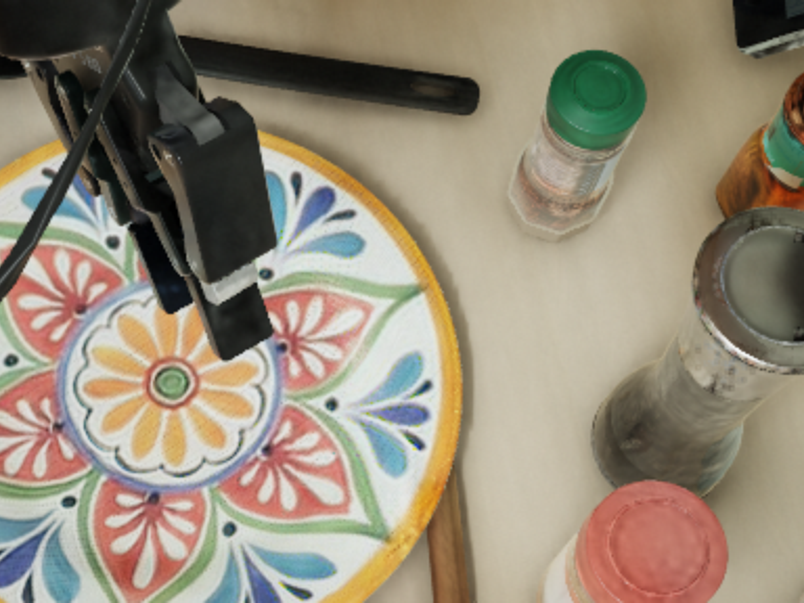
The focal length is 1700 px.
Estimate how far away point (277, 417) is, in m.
0.78
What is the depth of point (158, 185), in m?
0.55
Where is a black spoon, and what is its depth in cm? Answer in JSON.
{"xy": [233, 70], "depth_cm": 84.0}
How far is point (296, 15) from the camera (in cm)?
86.7
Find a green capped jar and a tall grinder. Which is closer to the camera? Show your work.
Green capped jar: pixel (545, 206), depth ≈ 78.6 cm
Tall grinder: pixel (671, 415), depth ≈ 70.4 cm
Depths: 70.4 < 78.6
Closer to the camera: tall grinder
